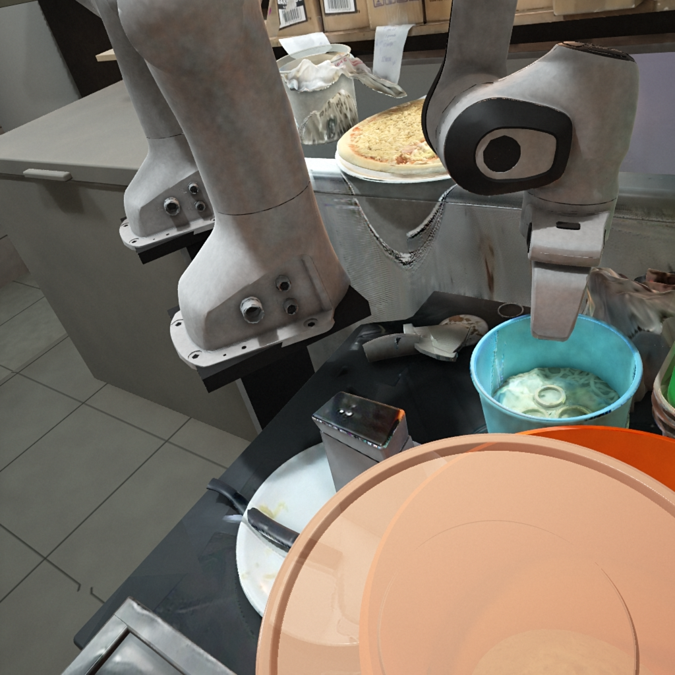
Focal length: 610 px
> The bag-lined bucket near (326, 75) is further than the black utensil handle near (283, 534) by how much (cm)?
40
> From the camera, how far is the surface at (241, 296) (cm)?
64
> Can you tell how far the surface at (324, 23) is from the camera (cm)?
125
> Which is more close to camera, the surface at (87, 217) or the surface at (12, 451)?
surface at (87, 217)
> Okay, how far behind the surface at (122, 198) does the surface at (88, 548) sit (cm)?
24
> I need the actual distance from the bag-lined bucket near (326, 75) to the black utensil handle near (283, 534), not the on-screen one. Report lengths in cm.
79
